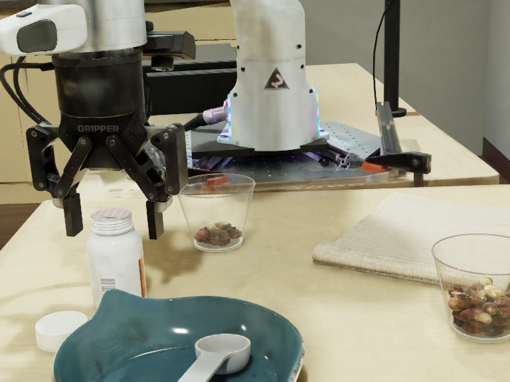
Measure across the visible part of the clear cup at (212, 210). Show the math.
Actual span: about 7.5 cm
Edge pixels: (180, 203), (247, 218)
Apparent span = sqrt((247 - 180)^2 + (218 - 203)^2) = 69 px
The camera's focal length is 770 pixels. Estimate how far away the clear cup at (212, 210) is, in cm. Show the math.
Depth = focal length * actual span / apparent span = 770 * 7.5 / 69 = 83.7 cm
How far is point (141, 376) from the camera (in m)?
0.581
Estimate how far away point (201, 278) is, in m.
0.766
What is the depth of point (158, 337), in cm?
62.5
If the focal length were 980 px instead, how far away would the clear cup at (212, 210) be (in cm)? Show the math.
Depth = focal length * actual span / apparent span = 980 * 7.5 / 69 = 106.5 cm
